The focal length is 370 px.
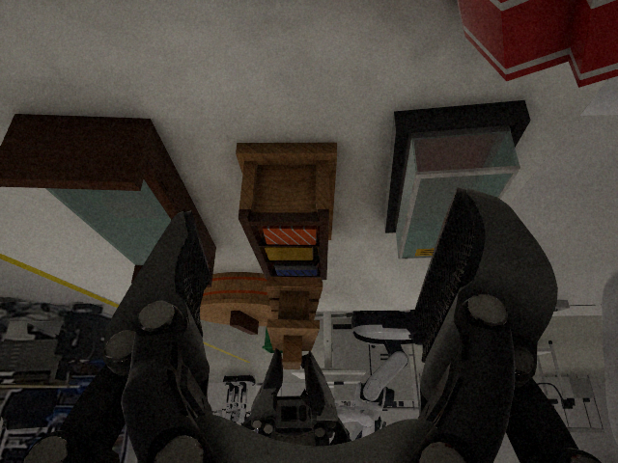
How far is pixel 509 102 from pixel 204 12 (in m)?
0.181

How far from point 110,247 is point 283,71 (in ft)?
1.165

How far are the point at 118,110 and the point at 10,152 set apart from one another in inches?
2.73

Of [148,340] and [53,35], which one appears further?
[53,35]

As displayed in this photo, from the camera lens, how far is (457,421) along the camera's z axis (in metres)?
0.062

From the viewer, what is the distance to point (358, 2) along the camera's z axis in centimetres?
17.2

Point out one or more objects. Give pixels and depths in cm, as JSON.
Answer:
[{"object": "tray", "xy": [519, 121], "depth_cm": 21.9}, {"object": "yellow block", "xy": [288, 254], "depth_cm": 31.2}, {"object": "presser", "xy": [291, 302], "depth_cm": 26.9}]

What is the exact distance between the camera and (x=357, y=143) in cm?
26.6

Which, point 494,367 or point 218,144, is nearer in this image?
point 494,367

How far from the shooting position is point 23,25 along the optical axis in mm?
186

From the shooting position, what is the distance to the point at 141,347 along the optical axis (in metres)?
0.077

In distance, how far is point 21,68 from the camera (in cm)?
21.0

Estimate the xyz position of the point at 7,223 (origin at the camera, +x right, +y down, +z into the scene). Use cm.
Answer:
(-32.3, -0.9, 39.8)

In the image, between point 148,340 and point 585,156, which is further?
point 585,156

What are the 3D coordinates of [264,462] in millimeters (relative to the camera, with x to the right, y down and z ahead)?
(-8, 40, 64)

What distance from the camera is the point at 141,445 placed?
6.0 cm

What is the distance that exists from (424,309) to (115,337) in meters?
0.095

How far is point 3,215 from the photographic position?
381 mm
